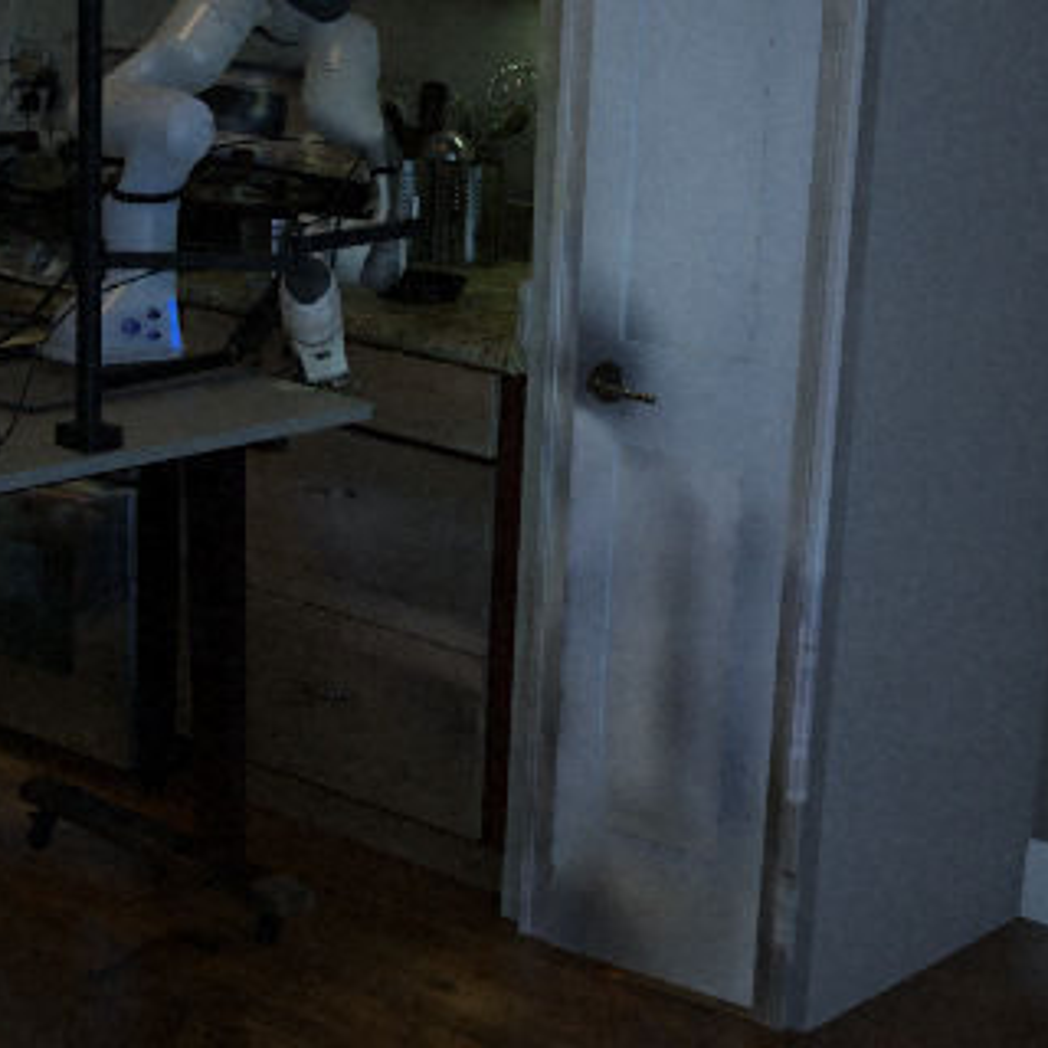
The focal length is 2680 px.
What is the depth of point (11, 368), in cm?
388.3
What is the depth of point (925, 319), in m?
3.72
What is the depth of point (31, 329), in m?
4.55
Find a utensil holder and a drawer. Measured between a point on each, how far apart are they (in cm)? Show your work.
Utensil holder: at (443, 253), depth ≈ 463.5 cm
Drawer: at (397, 718), depth ≈ 425.4 cm
Offset across the image ≈ 77.8 cm
Depth offset = 463.5 - 425.4 = 38.1 cm
Total distance = √(offset across the image² + depth offset²) = √(77.8² + 38.1²) = 86.6 cm
